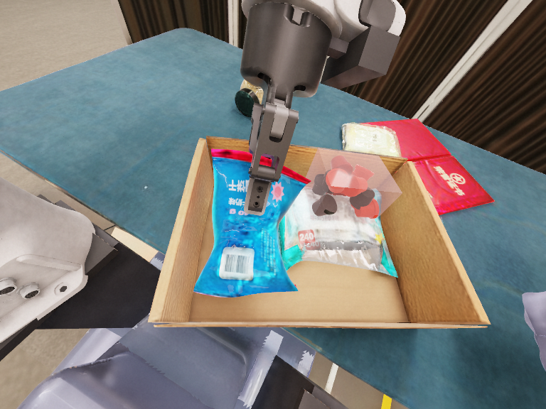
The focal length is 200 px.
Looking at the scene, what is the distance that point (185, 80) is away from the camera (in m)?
0.579

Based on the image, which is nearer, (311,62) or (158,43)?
(311,62)

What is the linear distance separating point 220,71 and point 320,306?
27.77 inches

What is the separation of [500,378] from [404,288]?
0.172m

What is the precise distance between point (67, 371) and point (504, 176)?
0.973 meters

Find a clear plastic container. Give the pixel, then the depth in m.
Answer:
[347, 176], 0.279 m

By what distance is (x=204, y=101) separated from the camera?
0.540 m

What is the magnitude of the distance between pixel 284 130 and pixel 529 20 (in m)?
1.024

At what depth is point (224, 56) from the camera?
68.4cm

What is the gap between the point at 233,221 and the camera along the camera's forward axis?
0.212 m

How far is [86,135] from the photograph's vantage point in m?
0.425

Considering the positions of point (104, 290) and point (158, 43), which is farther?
point (158, 43)

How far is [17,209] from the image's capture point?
215 mm

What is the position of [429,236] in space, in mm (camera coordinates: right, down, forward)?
(235, 48, 299)

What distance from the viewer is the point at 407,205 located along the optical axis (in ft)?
1.136

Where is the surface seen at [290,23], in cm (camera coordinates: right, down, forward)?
(1.3, -13.2, 14.5)

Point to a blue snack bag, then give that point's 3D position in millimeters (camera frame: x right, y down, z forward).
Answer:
(249,251), at (-26, 51, 217)

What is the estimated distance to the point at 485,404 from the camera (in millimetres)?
278

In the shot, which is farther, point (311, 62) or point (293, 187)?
point (293, 187)
